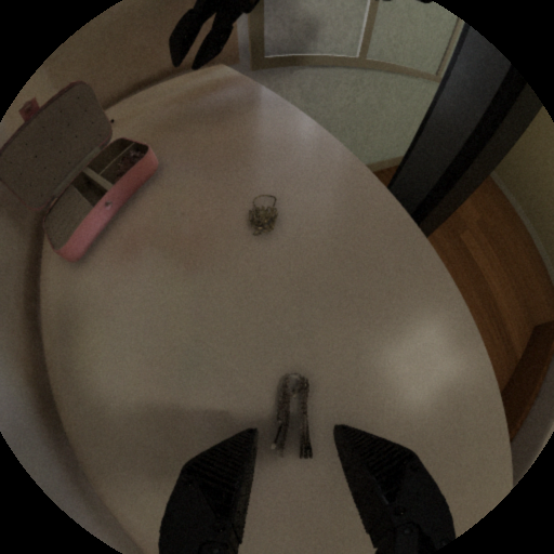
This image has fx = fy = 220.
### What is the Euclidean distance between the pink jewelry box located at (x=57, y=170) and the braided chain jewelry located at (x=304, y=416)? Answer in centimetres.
Roughly 37.7 centimetres in a straight line.

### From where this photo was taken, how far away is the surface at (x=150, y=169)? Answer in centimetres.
The depth is 19.5 centimetres.

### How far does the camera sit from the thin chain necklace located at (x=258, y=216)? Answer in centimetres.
Maybe 17.7 centimetres.

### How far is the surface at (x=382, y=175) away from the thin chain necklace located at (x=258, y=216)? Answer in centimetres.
Looks like 137.8 centimetres.

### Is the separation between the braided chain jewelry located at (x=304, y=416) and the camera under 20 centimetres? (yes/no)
Yes.

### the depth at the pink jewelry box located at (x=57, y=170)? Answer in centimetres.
It's roughly 15.3 centimetres from the lens.

